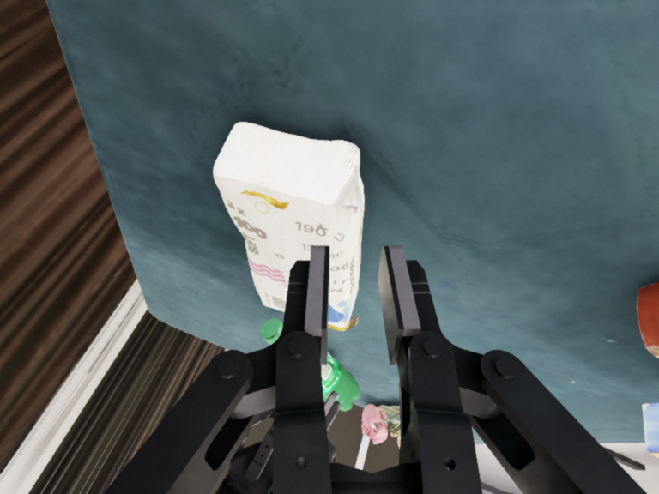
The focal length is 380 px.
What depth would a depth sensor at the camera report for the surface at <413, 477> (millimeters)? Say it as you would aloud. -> eighty-five millimetres
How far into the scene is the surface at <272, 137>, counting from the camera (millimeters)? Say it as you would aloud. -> two hundred forty-two millimetres
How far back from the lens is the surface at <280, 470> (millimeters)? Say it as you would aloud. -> eighty millimetres
